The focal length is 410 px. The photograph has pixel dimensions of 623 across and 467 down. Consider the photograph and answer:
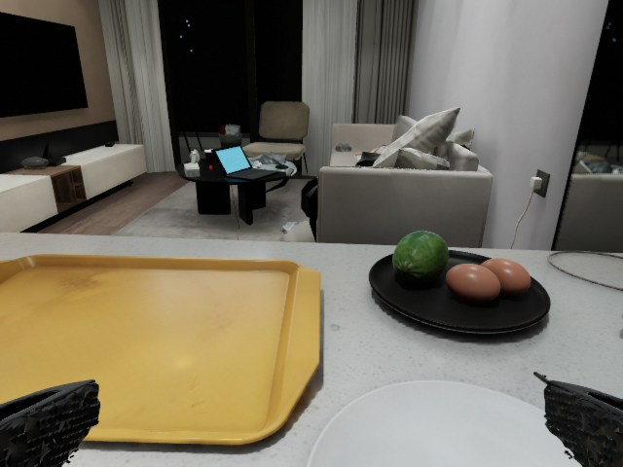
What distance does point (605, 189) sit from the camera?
116.2 cm

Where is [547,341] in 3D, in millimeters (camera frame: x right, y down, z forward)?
(237, 108, 416)

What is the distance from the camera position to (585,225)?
49.27 inches

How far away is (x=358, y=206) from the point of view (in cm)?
207.4

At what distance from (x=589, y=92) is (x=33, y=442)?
154.2cm

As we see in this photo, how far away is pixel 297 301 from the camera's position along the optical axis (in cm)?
42.7

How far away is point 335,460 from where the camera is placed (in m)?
0.27

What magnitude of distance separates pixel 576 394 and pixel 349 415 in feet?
0.77

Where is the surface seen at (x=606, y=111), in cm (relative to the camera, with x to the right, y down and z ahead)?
(83.3, -34.4, 116.9)

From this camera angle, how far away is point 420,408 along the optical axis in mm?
315

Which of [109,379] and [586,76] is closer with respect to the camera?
[109,379]

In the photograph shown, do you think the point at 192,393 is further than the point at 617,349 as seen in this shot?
No

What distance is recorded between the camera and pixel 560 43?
56.75 inches

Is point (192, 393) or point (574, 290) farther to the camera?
point (574, 290)

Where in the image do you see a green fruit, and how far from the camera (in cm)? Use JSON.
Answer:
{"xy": [425, 261], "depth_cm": 47.7}

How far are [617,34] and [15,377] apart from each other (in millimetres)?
1497

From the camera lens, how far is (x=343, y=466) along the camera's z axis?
26.7cm

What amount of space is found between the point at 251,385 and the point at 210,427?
5.1 cm
